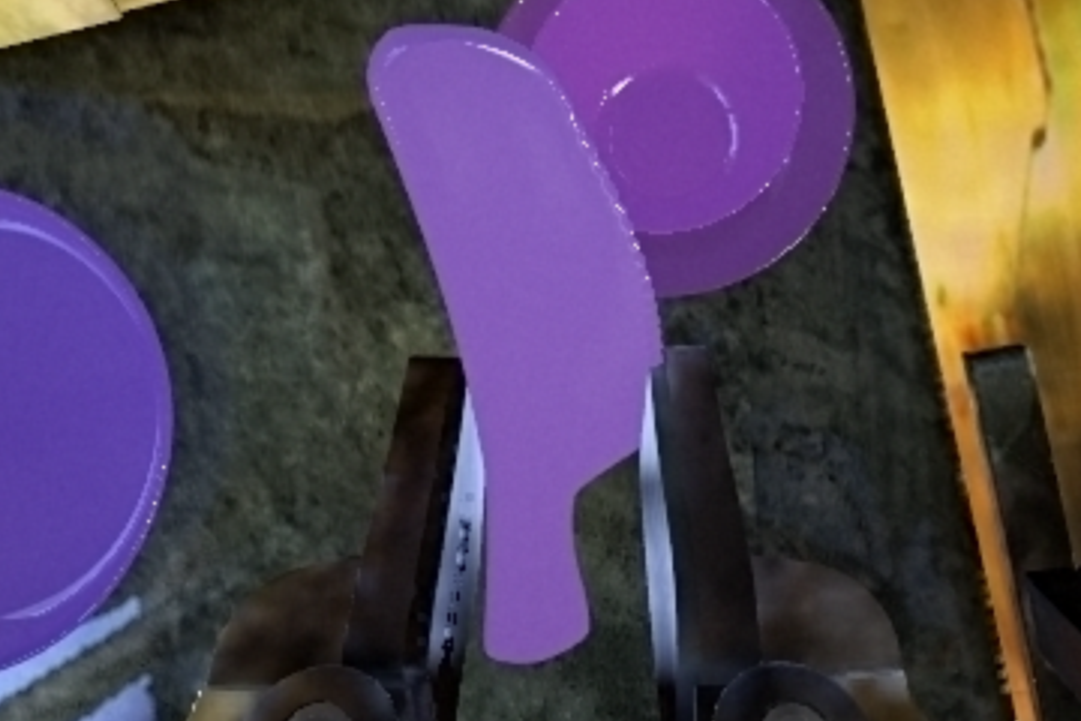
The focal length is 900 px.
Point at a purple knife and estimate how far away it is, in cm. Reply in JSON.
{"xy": [478, 199], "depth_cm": 7.0}
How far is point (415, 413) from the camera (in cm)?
9.3
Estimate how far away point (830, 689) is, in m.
0.067
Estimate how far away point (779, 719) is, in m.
0.065
